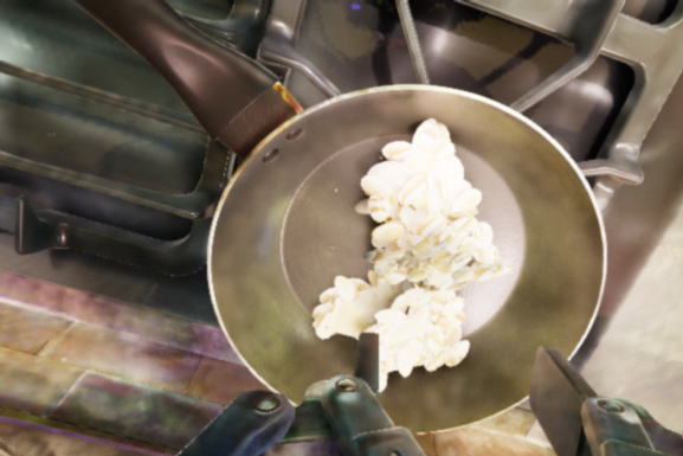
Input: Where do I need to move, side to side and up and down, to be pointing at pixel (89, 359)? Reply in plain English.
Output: Translate 23.4 centimeters to the left and 9.0 centimeters down.
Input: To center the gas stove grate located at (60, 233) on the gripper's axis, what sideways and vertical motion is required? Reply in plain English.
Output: 23.1 centimeters to the left and 0.7 centimeters up to line up with the gas stove grate located at (60, 233).
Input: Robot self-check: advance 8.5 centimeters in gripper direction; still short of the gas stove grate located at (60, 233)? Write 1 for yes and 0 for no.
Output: 1
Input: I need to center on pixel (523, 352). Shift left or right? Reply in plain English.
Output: Looks like right.
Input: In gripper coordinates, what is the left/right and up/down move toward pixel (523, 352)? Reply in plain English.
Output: Aligning the claw with pixel (523, 352) in the tool frame takes 6.0 centimeters to the right and 5.5 centimeters down.
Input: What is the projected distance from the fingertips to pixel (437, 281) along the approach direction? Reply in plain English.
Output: 7.6 centimeters more.
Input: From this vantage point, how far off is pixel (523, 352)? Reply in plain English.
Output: Looks like 29.1 centimeters.
